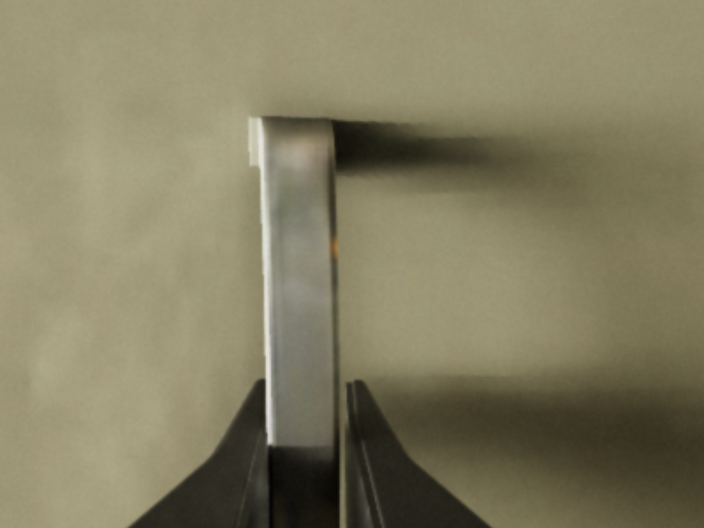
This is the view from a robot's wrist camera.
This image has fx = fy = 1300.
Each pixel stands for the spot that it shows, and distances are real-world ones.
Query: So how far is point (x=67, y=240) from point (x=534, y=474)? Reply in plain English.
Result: The distance is about 8.1 centimetres.
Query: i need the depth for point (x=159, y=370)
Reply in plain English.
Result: Looks like 19.6 centimetres.
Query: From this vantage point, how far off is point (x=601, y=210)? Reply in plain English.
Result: Its depth is about 19.5 centimetres.
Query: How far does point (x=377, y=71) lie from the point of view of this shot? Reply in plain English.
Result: The depth is 18.6 centimetres.
